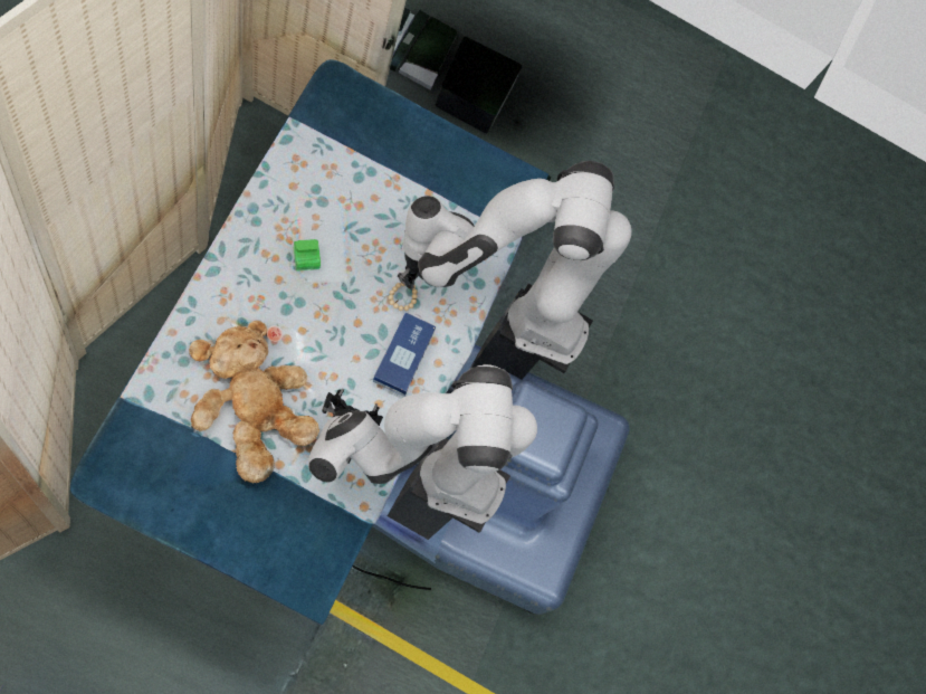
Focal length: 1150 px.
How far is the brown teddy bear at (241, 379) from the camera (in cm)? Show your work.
Real span: about 37.1 cm
Edges: (224, 330), (273, 468)
Span in the image = sqrt((273 - 224)^2 + (468 - 330)^2) = 146 px
Depth = focal length * real span / span in the image = 1150 * 37.1 / 146 = 292.2 cm
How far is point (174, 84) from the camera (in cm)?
271.8
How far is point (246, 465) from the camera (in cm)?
281.5
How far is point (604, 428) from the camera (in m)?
3.54
